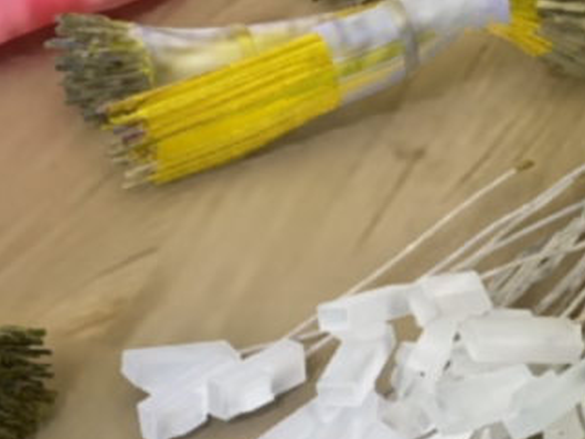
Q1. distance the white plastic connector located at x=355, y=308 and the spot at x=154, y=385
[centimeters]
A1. 6.9

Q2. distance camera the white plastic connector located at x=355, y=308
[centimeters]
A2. 75.7

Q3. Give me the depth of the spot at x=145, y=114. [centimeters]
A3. 91.6

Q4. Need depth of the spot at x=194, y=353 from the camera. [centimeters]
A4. 81.0

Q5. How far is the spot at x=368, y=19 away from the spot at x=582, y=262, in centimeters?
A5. 11.6

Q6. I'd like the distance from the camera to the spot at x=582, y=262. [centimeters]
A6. 83.5

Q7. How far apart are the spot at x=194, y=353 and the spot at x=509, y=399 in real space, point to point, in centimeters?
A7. 9.4

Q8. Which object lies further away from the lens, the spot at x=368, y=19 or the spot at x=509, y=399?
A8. spot at x=368, y=19

